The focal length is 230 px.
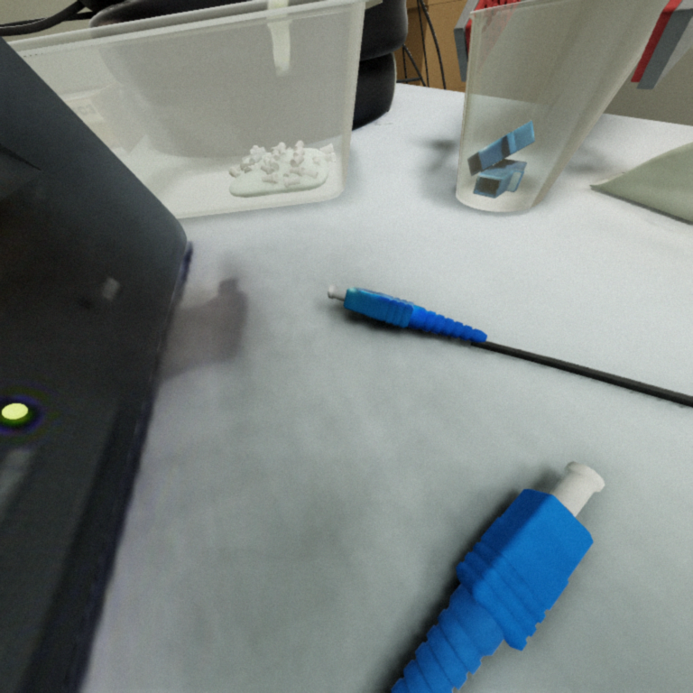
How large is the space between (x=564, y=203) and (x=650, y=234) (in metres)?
0.04

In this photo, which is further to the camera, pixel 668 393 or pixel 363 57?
pixel 363 57

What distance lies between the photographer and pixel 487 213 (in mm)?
125

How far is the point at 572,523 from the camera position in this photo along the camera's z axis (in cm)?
4.2

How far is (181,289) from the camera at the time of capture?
111 millimetres

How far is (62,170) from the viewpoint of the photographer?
0.253ft

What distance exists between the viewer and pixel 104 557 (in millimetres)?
54

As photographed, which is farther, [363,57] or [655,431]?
[363,57]

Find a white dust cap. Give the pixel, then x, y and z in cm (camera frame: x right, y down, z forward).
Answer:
[573,494], at (4.4, 2.9, 4.5)

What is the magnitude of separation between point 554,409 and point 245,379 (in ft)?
0.30

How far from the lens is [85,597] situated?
0.05m

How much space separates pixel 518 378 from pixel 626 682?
5.6 centimetres

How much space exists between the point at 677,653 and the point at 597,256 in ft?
0.39

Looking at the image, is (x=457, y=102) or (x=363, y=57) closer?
(x=363, y=57)

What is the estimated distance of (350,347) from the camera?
3.22 inches

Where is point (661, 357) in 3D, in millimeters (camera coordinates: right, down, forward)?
(94, 3, 69)

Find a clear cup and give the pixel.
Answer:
(521, 70)

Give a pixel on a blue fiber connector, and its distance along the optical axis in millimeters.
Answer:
(516, 562), 40 millimeters

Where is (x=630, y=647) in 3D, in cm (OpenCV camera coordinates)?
(4.9, 5.2, 4.0)

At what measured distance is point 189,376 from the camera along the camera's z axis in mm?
81
